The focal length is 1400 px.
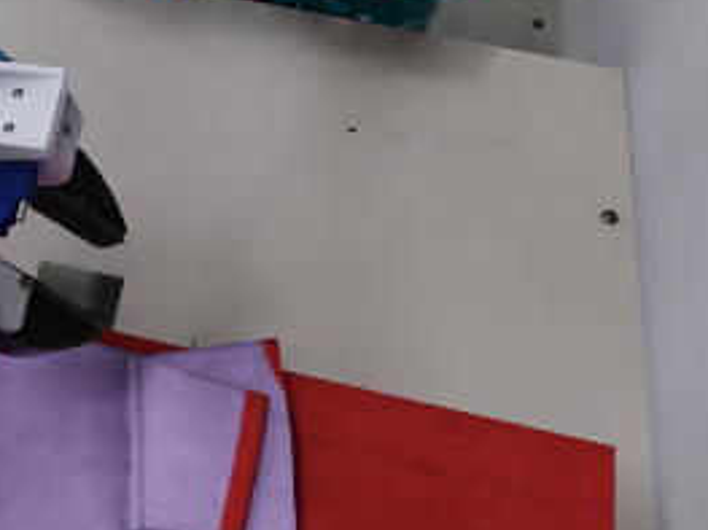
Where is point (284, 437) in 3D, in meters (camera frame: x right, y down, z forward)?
(-0.039, 0.097, 0.785)

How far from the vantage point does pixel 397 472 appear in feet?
2.634

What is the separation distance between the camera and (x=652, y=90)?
1146 millimetres

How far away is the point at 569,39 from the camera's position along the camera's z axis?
142.5 centimetres

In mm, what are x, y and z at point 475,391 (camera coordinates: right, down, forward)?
(82, 88, 983)

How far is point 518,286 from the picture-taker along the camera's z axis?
1.052 meters

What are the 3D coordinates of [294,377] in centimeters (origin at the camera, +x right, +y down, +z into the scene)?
(-3.5, 6.7, 82.7)

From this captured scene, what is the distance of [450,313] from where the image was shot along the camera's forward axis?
1022 millimetres

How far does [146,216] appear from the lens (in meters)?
1.015

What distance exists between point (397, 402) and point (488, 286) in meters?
0.233

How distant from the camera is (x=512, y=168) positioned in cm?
112.7

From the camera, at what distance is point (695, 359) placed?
37.23 inches

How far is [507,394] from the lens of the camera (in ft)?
3.242
